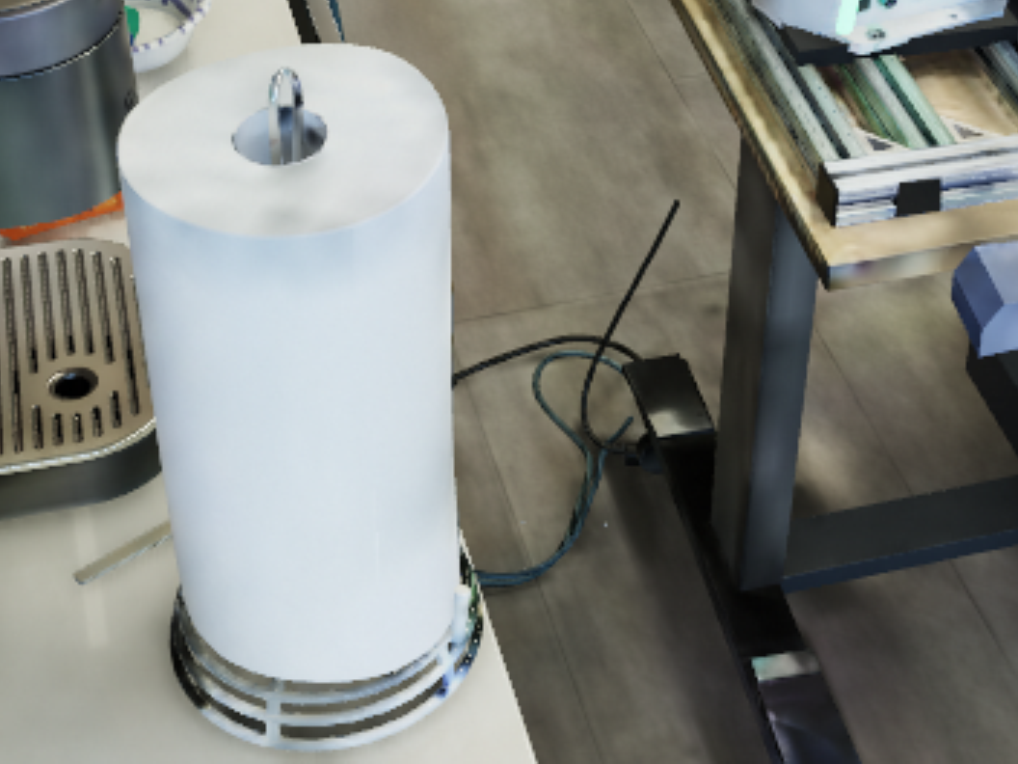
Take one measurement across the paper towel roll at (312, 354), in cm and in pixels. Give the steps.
Real span ≈ 31.7 cm
Endpoints: (269, 49), (359, 679)
Apparent span = √((359 - 269)² + (679 - 49)²) = 636 px
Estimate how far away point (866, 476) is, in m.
2.420
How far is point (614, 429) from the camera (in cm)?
246.5
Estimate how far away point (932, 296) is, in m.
2.693
